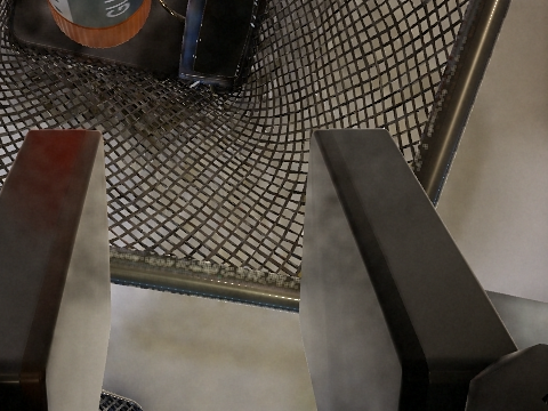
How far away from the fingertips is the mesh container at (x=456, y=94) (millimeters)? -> 80 mm.
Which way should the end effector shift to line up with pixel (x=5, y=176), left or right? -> Left.
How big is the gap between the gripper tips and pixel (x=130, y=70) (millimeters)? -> 166 mm.
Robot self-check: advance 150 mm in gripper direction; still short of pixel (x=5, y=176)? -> No.
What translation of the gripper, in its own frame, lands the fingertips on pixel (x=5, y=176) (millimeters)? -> 38 mm left, 32 mm down, 85 mm forward.
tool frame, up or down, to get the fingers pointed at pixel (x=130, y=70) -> Down.
